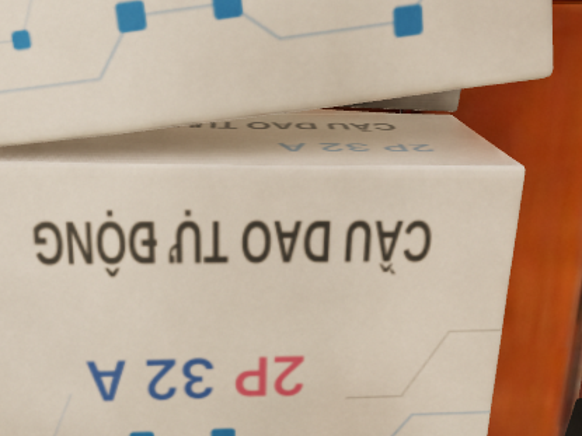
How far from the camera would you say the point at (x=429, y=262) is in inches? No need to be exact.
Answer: 4 inches
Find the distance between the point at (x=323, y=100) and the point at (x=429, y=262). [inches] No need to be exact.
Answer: 1 inch
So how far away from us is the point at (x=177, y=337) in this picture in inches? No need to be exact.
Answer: 4 inches
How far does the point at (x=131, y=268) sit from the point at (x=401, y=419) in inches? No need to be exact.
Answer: 2 inches
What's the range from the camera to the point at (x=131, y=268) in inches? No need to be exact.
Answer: 4 inches
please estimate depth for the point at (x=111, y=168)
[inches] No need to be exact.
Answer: 4 inches
